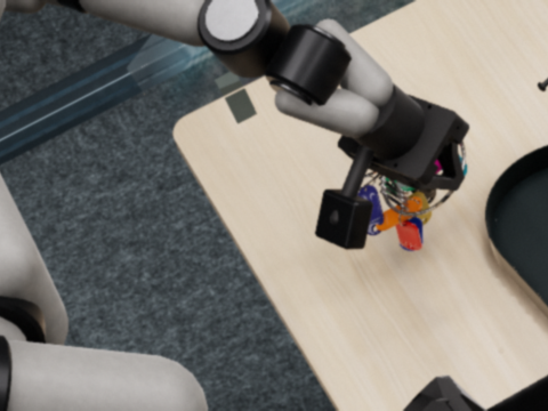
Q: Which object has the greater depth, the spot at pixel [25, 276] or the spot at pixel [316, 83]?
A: The spot at pixel [316, 83].
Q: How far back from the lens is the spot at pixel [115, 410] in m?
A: 1.60 m.
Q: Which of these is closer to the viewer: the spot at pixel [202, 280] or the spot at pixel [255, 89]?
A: The spot at pixel [255, 89].
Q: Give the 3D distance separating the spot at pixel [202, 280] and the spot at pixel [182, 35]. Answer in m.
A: 1.15 m.
